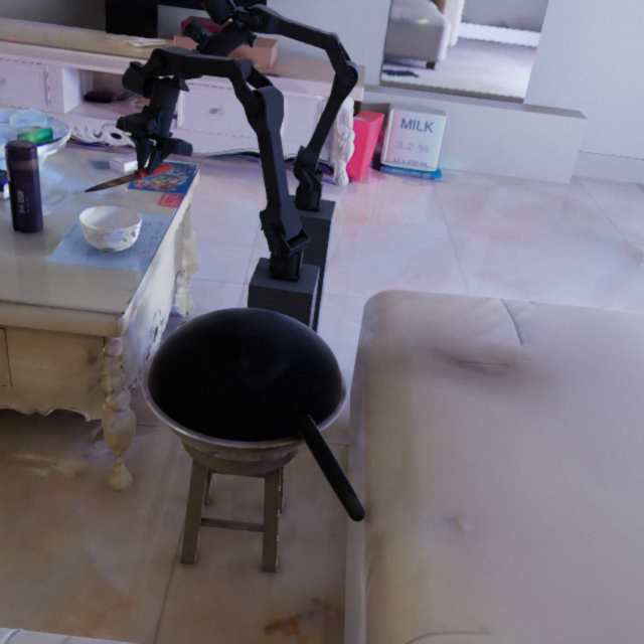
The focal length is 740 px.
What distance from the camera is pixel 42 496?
5.208 feet

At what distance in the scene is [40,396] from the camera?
1513 mm

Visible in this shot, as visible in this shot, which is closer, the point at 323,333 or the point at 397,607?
the point at 397,607

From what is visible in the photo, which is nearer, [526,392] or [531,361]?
[526,392]

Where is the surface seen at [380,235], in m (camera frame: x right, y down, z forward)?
(0.239, -0.350, 3.005)

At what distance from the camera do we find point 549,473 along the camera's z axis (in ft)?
3.864

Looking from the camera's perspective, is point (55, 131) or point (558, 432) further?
point (55, 131)

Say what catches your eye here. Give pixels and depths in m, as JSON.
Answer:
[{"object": "white round container", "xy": [113, 221], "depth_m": 1.619}, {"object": "basin", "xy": [285, 444], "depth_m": 1.221}, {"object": "black wok", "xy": [225, 363], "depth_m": 1.231}, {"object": "low stool", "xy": [227, 467], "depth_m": 1.317}]

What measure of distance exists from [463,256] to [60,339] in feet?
6.087

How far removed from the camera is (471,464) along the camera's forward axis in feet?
3.884

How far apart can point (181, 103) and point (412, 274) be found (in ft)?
4.639

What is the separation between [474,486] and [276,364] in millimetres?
376

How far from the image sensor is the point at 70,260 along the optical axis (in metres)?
1.522

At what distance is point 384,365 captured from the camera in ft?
4.836

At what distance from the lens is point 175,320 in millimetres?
2264

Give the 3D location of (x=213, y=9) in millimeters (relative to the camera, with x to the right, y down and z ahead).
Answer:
(-256, -740, 1751)

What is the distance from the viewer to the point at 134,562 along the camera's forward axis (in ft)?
4.807

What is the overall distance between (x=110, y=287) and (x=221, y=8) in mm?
762
